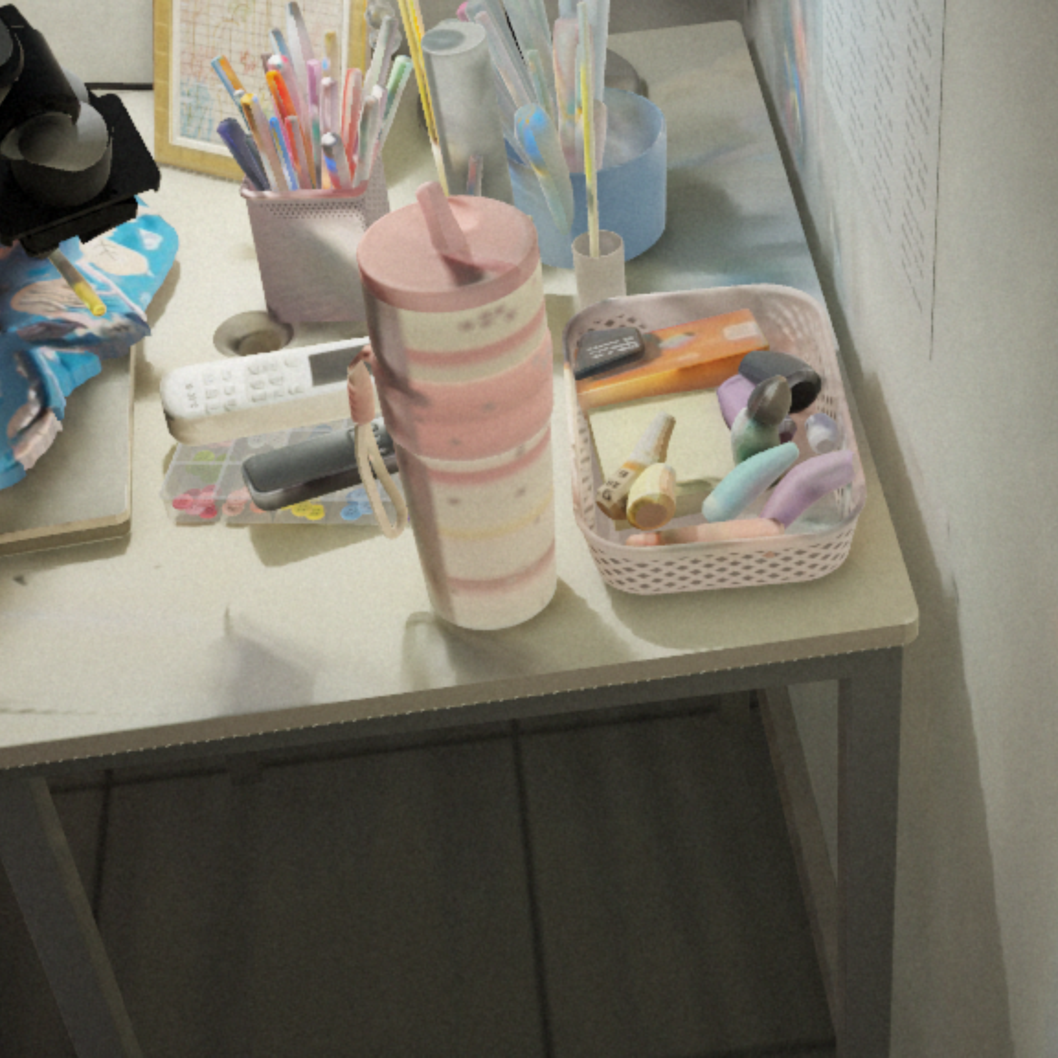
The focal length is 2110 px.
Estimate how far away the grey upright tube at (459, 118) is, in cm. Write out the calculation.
True size ≈ 3.8 cm
Opposite edges: (435, 122), (499, 112)
Apparent size = √((499 − 435)² + (122 − 112)²) = 65 px
Distance from the camera = focal length × true size / apparent size = 2110 × 3.8 / 65 = 123.4 cm
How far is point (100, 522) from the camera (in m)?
1.188
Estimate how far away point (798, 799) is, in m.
1.551
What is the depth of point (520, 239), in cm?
99.2
